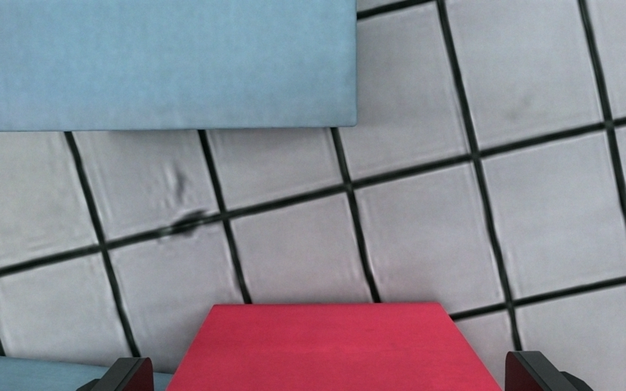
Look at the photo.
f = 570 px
**Question:** What's the camera depth reading for the spot at x=239, y=172, in mm?
**Answer:** 172 millimeters

**Question:** Find the depth of the spot at x=267, y=237. [mm]
**Answer:** 175 millimeters

**Question:** From this vantage point, how far off is the spot at x=2, y=125, in mm?
**Answer:** 101 millimeters

**Question:** Guess how far the spot at x=262, y=30 is from the lens. [mm]
**Answer:** 99 millimeters

**Question:** What is the depth value of the spot at x=58, y=163, in mm?
**Answer:** 172 millimeters

**Question:** What is the depth value of the spot at x=528, y=249, in mm?
**Answer:** 173 millimeters

**Question:** Could you estimate how far the spot at x=254, y=167 is from the camera, in mm?
**Answer:** 172 millimeters

**Question:** Please compute the straight-line distance between the spot at x=254, y=167 and the spot at x=2, y=125. [mm]
**Answer:** 80 millimeters

